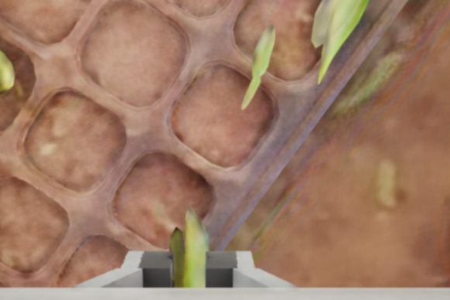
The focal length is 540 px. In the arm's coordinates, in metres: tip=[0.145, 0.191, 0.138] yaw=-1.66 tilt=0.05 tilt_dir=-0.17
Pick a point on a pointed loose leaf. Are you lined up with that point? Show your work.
Pointed loose leaf: pixel (328, 20)
Spot straight below the gripper: (194, 230)
Gap right in the image ≈ 0.051 m
Gap up in the image ≈ 0.084 m
Image right, in the arm's axes = (cos(yaw), sin(yaw)) = (cos(-1.66), sin(-1.66)) = (-0.089, -0.996)
Image up, in the arm's axes = (-sin(yaw), cos(yaw)) = (0.996, -0.089)
Move = gap right * image right + gap up * image up = 0.051 * (-0.089, -0.996) + 0.084 * (0.996, -0.089) = (0.079, -0.058) m
Goal = tip + move = (0.145, 0.191) + (0.079, -0.058) = (0.224, 0.133) m
Distance to move = sqrt(0.079^2 + (-0.058)^2) = 0.098 m
Lined up (within 0.02 m)? 0.098 >= 0.02, so no
